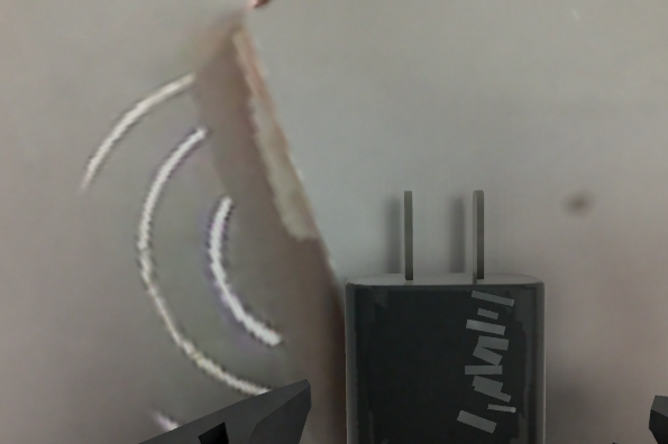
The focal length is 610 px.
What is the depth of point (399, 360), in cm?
10.3
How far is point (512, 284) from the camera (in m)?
0.10
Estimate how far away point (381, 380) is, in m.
0.10
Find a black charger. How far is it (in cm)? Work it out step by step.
Location: (473, 399)
Endpoints: (345, 355), (545, 355)
Size in pixels = 545 - 345 = 200 px
Physical size ≈ 3.4 cm
Depth = focal length · physical size / size in pixels = 610 · 3.4 / 200 = 10.4 cm
